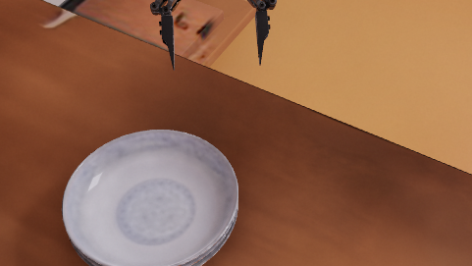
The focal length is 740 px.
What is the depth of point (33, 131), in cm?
101.8
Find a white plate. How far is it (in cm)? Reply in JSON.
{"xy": [134, 220], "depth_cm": 88.3}
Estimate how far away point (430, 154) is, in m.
2.136
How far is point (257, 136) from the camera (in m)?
1.024
